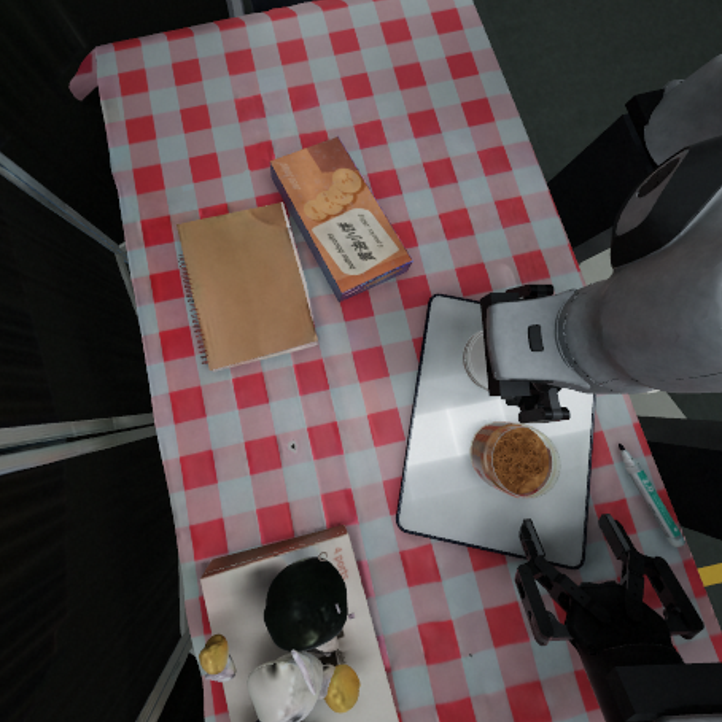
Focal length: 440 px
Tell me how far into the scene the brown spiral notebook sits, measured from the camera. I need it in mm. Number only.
585
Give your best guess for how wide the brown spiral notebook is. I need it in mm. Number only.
153
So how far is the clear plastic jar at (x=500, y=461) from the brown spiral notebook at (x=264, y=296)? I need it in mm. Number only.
347
